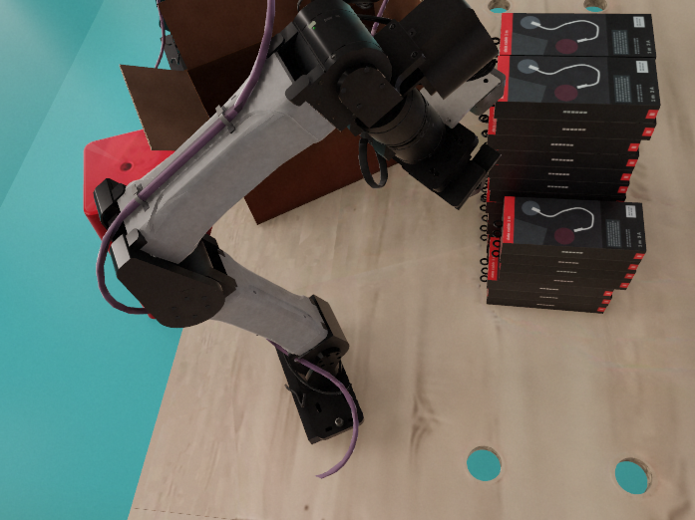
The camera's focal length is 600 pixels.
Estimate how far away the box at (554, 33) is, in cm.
70.5
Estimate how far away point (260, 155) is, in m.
0.464
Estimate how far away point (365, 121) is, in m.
0.465
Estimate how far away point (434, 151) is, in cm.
57.4
